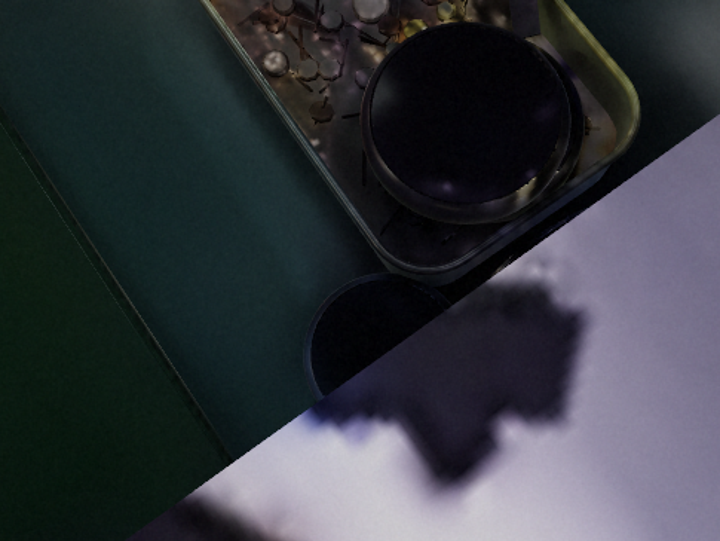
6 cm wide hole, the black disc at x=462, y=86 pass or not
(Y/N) Y
